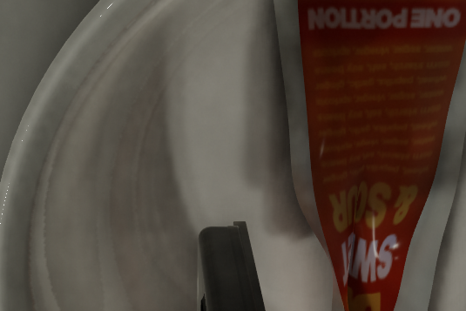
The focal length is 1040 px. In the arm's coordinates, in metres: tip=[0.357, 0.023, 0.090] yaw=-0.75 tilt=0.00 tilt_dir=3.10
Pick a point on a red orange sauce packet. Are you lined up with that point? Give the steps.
Red orange sauce packet: at (353, 131)
Where the gripper would land: (342, 234)
Error right in the image ≈ 0.001 m
Error up in the image ≈ 0.018 m
Image right, in the arm's axes = (cos(yaw), sin(yaw)) = (cos(-0.75), sin(-0.75)) = (0.732, -0.682)
Image up, in the arm's axes = (-sin(yaw), cos(yaw)) = (0.682, 0.732)
Move = error right * image right + error up * image up = 0.001 * (0.732, -0.682) + 0.018 * (0.682, 0.732) = (0.013, 0.012) m
Target = tip + move = (0.357, 0.023) + (0.013, 0.012) = (0.370, 0.035) m
Distance to move = sqrt(0.013^2 + 0.012^2) = 0.018 m
Lined up (within 0.02 m)? 0.018 < 0.02, so yes
